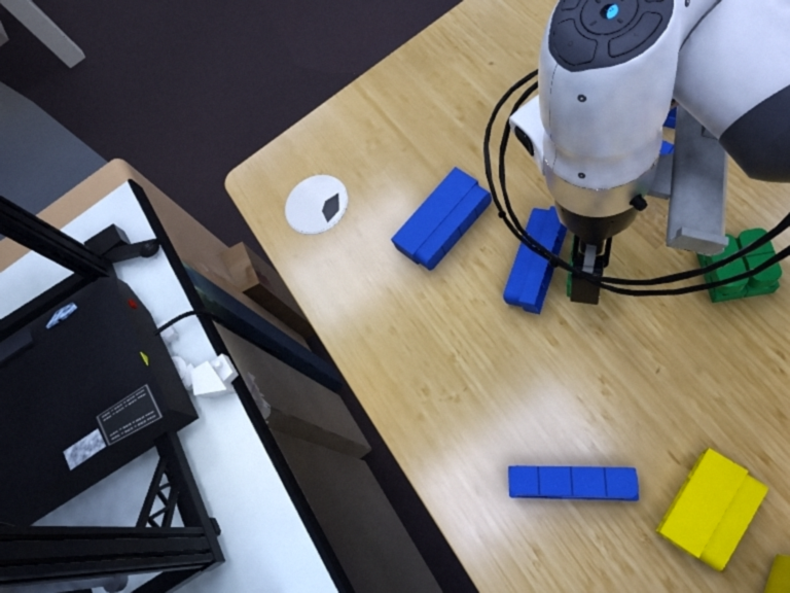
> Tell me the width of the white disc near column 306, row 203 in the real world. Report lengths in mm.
The width across the white disc near column 306, row 203 works out to 88 millimeters.
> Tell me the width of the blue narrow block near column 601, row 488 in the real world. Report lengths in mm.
The width across the blue narrow block near column 601, row 488 works out to 34 millimeters.
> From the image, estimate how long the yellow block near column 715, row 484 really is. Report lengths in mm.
The estimated length of the yellow block near column 715, row 484 is 97 millimeters.
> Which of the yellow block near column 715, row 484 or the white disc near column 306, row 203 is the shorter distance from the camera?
Comparing the yellow block near column 715, row 484 and the white disc near column 306, row 203, the smaller distance from the camera belongs to the yellow block.
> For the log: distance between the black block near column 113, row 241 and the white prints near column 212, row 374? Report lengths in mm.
Straight-line distance, the black block near column 113, row 241 to the white prints near column 212, row 374: 265 millimeters.
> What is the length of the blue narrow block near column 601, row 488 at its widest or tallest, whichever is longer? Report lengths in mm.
The longest measurement of the blue narrow block near column 601, row 488 is around 123 millimeters.
